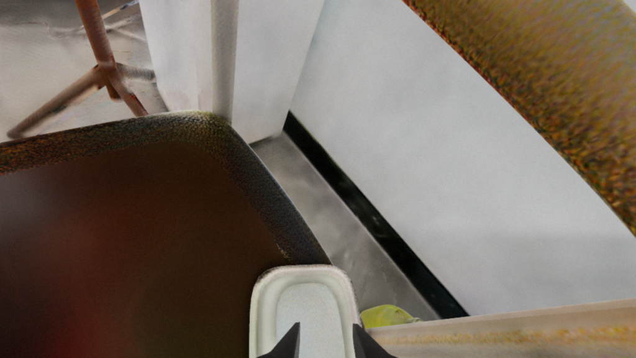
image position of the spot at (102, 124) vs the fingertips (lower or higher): higher
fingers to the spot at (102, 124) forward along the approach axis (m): 0.19
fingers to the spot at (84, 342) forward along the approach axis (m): 0.09
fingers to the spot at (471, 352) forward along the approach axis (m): 0.06
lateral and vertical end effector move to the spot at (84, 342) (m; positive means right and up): (-0.18, -0.06)
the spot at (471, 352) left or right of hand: right
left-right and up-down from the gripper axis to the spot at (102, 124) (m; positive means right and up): (-0.24, 0.12)
